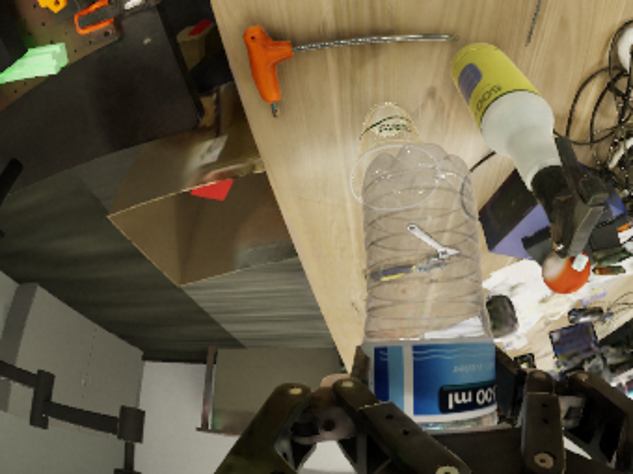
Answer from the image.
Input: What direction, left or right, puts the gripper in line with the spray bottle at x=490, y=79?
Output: Right.
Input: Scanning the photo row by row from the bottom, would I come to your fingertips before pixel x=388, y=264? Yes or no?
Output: Yes.
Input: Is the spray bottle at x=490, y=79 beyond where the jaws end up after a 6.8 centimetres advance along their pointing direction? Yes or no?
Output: Yes.
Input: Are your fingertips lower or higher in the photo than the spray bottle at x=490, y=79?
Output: Lower.
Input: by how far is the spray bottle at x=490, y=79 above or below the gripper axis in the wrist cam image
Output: Up 19.7 centimetres.
